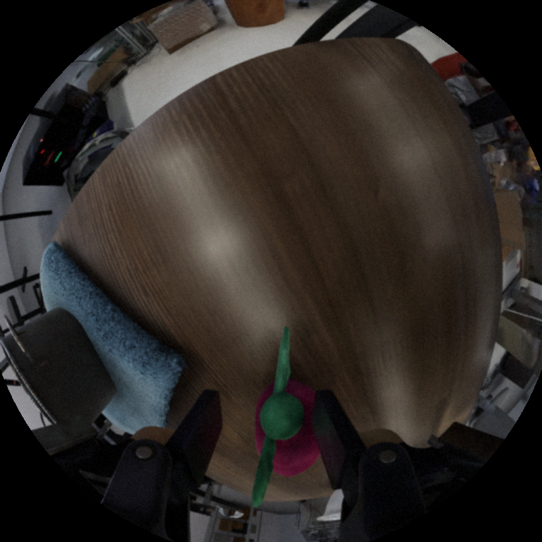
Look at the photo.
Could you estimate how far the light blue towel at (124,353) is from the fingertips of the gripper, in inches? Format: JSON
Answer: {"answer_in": 3.6}
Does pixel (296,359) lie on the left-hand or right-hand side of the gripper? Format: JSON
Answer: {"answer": "right"}
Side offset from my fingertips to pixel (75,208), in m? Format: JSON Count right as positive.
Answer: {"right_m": -0.162}
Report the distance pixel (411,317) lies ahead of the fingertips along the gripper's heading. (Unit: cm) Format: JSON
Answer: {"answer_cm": 3.1}
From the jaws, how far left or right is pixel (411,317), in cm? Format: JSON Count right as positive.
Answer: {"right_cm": 9.1}
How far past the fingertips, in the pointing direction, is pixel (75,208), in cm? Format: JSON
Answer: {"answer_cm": 2.6}
